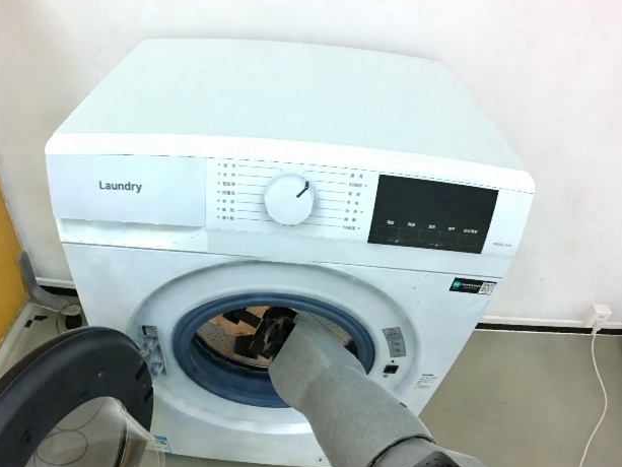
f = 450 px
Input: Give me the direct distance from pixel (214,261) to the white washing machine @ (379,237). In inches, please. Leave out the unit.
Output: 8.0
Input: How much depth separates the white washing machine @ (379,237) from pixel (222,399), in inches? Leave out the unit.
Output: 10.6
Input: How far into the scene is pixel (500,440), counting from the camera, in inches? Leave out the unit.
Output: 44.3
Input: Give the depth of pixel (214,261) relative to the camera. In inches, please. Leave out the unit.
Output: 21.4
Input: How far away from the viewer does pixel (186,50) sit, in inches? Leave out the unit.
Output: 29.1
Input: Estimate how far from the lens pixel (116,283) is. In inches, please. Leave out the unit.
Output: 22.2
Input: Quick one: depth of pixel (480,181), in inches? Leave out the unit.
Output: 19.7
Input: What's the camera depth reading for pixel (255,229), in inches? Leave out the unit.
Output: 20.3
